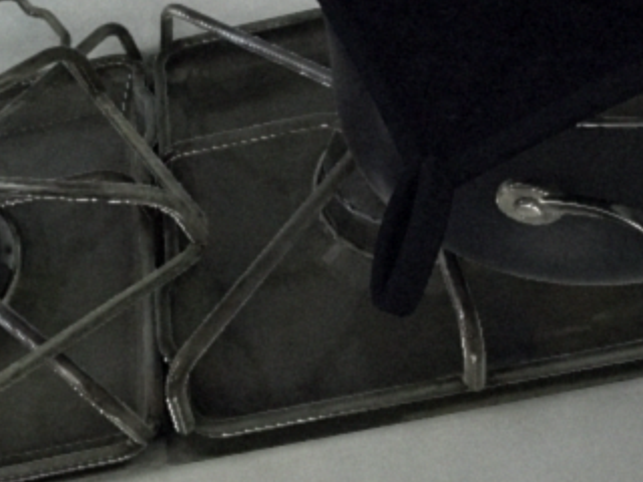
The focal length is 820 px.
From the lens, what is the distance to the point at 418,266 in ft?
0.568

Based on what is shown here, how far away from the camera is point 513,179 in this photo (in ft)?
0.741

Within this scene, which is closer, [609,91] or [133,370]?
[609,91]

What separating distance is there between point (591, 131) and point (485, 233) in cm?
5.8

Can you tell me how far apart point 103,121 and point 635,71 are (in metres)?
0.318

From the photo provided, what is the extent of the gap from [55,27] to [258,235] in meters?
0.142

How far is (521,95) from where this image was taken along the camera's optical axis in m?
0.180

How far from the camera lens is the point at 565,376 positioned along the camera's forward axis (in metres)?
0.302

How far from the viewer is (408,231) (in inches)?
6.78

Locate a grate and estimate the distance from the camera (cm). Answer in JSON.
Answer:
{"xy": [191, 217], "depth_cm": 28.5}

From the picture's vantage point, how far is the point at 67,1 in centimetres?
44.5

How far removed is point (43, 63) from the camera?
12.70 inches

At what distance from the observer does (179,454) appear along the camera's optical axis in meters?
0.301

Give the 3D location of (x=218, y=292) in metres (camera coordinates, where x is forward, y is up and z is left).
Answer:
(0.361, -0.022, 0.046)

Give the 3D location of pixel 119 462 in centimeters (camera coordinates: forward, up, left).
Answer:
(29.9, -7.9, 7.3)

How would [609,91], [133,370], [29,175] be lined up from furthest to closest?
[29,175] > [133,370] > [609,91]

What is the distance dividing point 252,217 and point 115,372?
0.305ft
